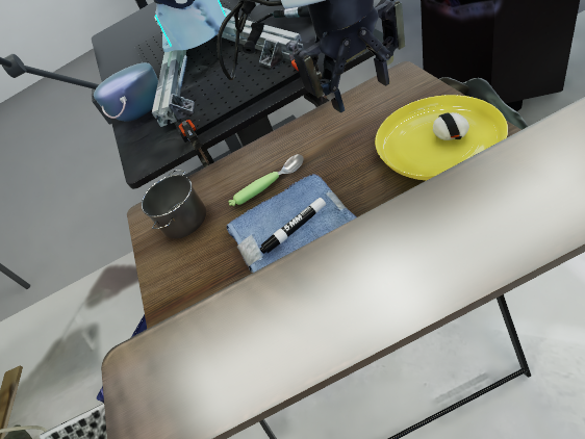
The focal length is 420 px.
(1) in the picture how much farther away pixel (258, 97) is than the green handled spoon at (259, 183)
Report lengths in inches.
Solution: 5.3 in.
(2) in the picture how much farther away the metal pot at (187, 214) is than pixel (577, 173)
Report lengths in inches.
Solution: 10.1 in.
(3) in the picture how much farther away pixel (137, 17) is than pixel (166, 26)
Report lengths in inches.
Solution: 19.9 in.
